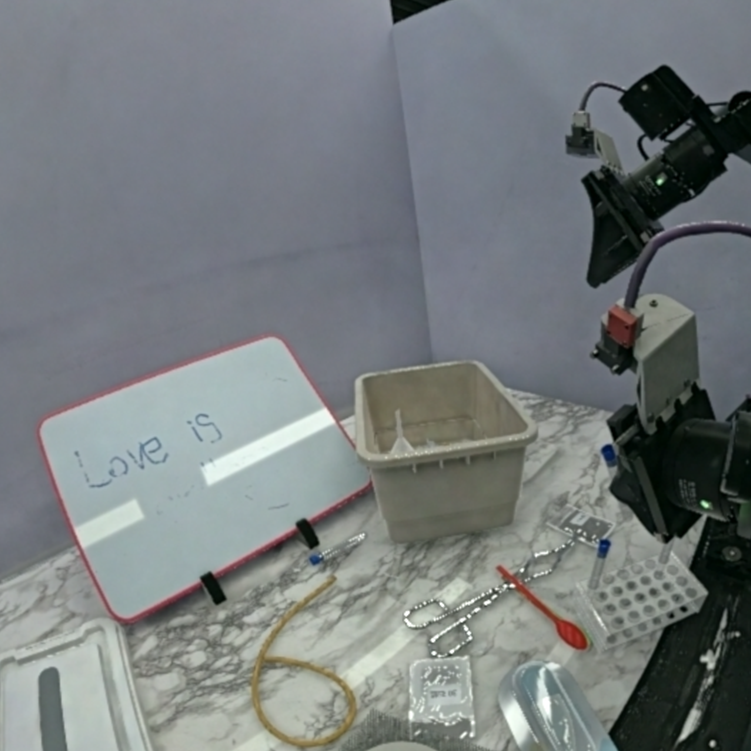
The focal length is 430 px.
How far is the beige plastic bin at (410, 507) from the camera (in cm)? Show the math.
Real span ~ 20.3 cm
Edge pixels: (359, 462), (537, 437)
Span in pixels = sqrt((537 - 359)**2 + (462 - 437)**2) = 180 px
Depth = focal length * real span / span in pixels = 430 * 20.3 / 180 = 48.5 cm
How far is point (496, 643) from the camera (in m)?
0.379
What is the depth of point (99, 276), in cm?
56.4
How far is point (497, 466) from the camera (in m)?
0.488
